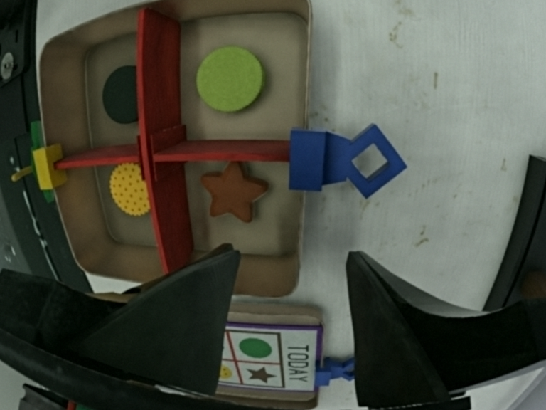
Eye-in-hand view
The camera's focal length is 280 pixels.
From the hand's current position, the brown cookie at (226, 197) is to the left.
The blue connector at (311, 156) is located 0.045 meters from the end effector's fingertips.
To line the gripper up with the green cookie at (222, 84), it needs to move 0.048 meters left.
